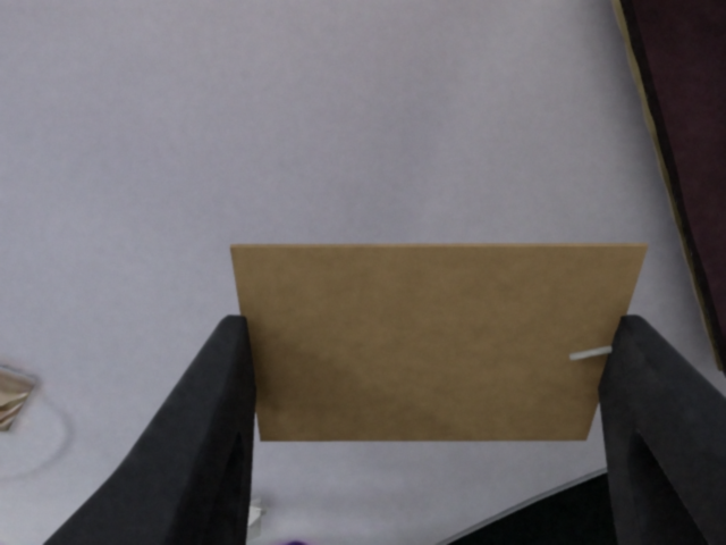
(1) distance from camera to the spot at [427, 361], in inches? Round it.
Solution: 4 in
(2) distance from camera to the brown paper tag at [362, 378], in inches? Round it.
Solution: 5 in
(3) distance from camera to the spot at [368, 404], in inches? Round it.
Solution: 5 in
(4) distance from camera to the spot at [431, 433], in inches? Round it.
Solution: 5 in
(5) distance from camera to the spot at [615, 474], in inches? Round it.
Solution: 4 in
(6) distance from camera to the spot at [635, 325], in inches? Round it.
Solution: 4 in
